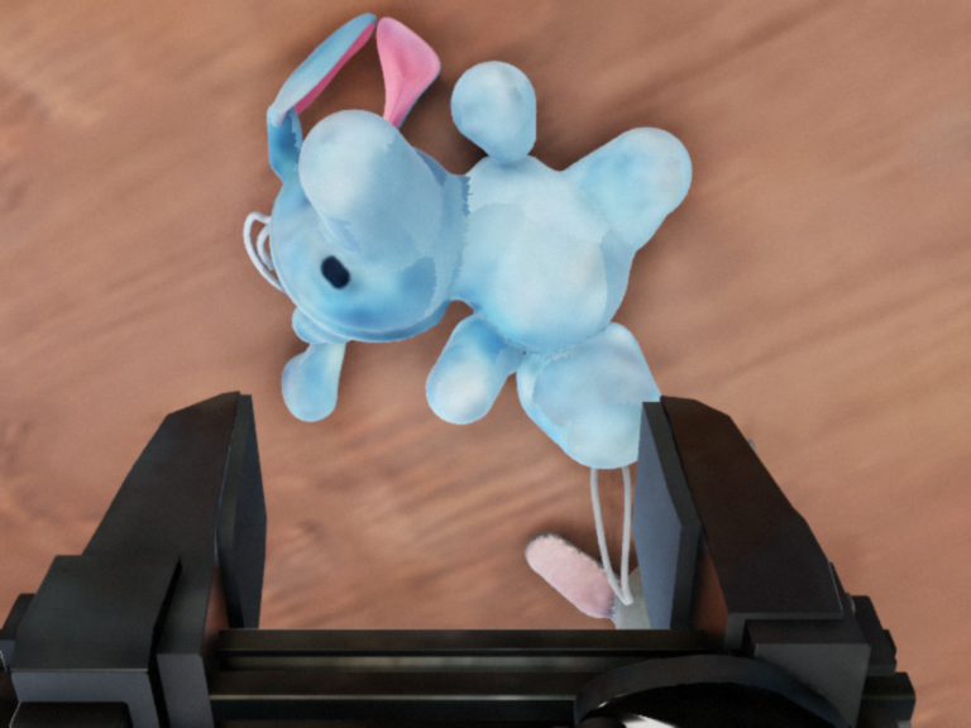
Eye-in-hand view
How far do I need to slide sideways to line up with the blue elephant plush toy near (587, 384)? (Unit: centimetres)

2.2 cm to the right

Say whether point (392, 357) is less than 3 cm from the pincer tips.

No

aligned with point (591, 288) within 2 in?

Yes

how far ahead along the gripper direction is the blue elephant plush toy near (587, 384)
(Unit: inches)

1.4 in

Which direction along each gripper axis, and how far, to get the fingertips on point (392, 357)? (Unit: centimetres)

1.4 cm to the left; 2.5 cm down; 6.9 cm forward

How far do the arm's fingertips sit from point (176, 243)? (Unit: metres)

0.089 m

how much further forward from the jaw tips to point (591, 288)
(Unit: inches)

1.5 in

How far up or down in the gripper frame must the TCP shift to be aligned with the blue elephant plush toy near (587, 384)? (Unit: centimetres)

1.0 cm down

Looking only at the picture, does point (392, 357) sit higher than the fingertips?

Yes

